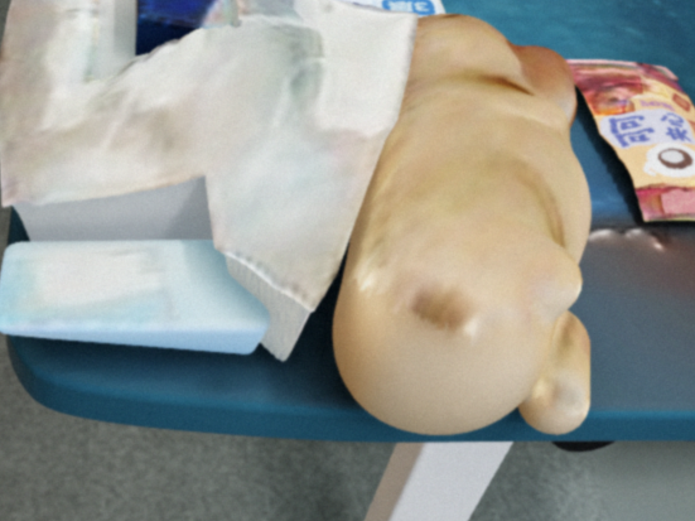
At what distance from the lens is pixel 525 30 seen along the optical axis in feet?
2.267

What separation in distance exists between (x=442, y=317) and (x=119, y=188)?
14.9 centimetres

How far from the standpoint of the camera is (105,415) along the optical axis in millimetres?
422

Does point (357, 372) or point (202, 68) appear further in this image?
point (202, 68)

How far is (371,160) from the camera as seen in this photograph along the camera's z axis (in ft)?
1.390

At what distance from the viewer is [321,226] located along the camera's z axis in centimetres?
39.3

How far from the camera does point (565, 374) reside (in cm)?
41.2

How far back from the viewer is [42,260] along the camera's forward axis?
396mm

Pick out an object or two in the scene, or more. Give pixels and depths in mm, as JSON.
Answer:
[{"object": "brown capybara plush", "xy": [492, 324], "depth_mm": 364}, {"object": "pale blue container", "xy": [169, 293], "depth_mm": 397}, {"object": "biscuit snack packet", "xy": [646, 135], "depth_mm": 596}]

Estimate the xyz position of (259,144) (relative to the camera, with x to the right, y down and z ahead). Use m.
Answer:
(-0.039, -0.051, 0.422)

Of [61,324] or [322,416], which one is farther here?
[322,416]

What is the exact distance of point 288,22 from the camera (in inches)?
18.45

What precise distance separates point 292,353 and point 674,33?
46.4 cm

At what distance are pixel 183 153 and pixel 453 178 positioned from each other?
0.120 m

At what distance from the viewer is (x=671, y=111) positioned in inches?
24.36

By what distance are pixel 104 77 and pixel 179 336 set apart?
13.8 centimetres

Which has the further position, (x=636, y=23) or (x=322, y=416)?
(x=636, y=23)

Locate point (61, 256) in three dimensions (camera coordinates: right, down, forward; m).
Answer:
(-0.119, -0.002, 0.400)
